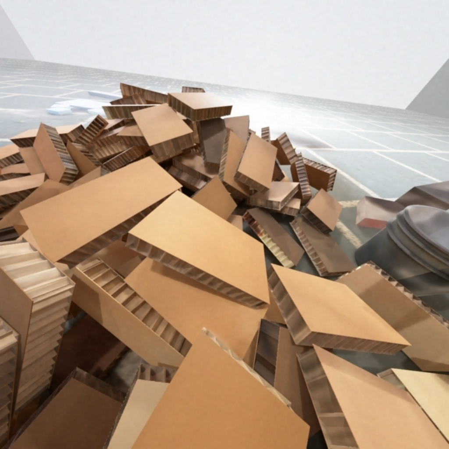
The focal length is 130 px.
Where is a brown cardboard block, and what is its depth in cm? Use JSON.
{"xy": [54, 152], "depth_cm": 37.6}
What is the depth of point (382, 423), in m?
0.116
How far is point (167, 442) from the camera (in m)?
0.084
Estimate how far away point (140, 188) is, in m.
0.204
